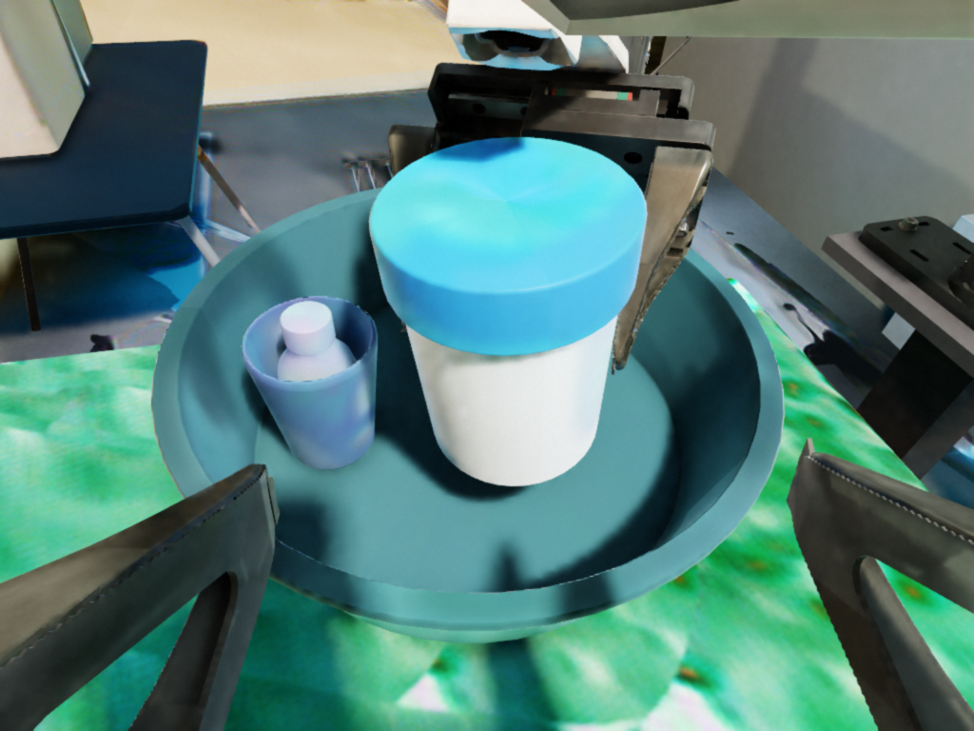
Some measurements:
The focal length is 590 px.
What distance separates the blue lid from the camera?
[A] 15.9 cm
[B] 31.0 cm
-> A
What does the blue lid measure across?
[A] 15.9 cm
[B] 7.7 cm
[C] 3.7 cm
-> B
